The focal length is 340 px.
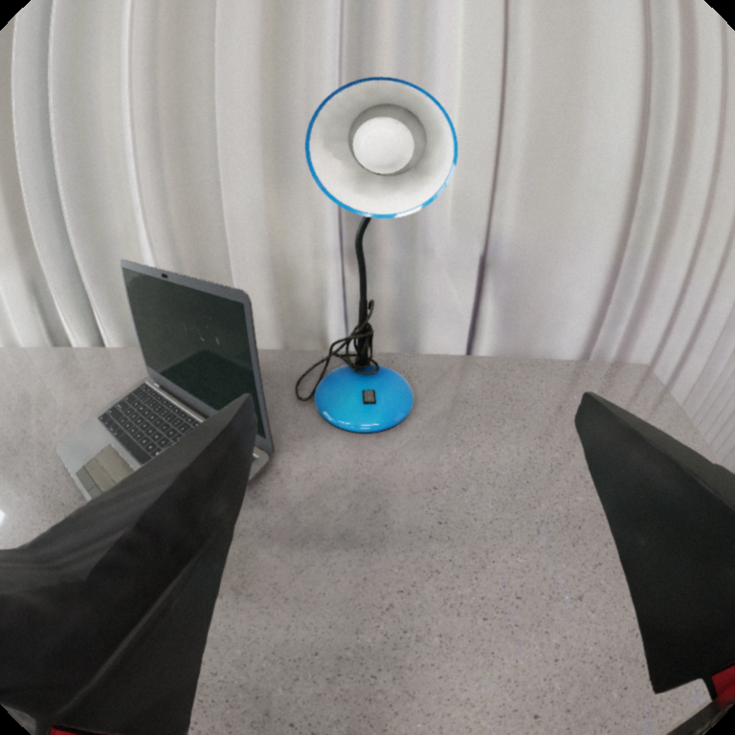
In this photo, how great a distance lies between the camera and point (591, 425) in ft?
0.240

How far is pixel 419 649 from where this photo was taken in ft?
0.760

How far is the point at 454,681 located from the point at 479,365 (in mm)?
480

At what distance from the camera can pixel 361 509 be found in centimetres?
35.6

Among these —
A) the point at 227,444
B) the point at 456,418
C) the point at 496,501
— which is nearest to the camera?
the point at 227,444

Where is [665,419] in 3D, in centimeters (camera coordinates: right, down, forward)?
(54.6, 9.5, 45.7)

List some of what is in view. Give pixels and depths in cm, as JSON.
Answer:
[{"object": "blue desk lamp", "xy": [394, 174], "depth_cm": 32.1}]

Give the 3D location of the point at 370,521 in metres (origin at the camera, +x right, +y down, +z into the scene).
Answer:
(0.004, 0.165, 0.344)

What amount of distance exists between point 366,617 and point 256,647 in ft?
0.349

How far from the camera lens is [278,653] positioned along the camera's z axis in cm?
22.4

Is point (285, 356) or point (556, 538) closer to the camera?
point (556, 538)

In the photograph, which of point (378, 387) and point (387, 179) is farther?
point (378, 387)

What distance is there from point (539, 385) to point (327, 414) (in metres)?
0.355

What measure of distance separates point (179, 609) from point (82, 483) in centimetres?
45.9

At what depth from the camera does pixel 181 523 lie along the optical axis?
0.047 metres

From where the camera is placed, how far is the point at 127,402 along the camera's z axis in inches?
17.91

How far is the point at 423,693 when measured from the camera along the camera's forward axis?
0.645 feet

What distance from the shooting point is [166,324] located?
39.3cm
